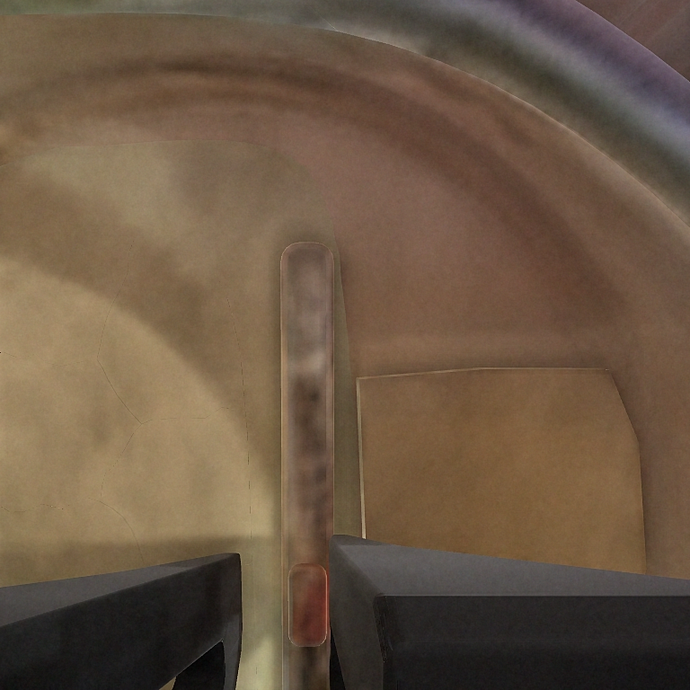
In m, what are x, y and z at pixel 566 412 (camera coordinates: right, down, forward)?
(0.035, 0.011, 0.111)

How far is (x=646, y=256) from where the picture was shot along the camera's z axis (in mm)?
90

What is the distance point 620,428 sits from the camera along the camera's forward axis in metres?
0.11

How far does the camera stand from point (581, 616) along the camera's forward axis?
27 mm

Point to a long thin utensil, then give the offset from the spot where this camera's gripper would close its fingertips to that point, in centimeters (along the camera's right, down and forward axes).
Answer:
(309, 535), offset (0.3, -0.6, 0.7)

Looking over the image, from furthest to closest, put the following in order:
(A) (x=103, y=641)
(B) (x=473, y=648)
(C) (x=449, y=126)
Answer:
(C) (x=449, y=126) > (A) (x=103, y=641) > (B) (x=473, y=648)

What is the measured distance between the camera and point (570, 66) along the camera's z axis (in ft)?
0.18

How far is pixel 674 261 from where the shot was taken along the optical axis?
8.3 cm

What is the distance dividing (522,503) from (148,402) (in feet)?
0.20

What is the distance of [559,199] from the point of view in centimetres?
10.1

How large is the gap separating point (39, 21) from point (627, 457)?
104 millimetres

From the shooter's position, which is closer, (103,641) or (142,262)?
(103,641)

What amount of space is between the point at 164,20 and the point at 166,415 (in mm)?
56

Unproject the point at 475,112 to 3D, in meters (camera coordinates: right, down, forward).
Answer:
(0.018, -0.032, 0.095)

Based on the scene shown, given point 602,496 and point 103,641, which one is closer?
point 103,641

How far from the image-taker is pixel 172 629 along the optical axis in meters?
0.07

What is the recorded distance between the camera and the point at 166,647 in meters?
0.06

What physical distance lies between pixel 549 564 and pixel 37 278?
0.09 meters
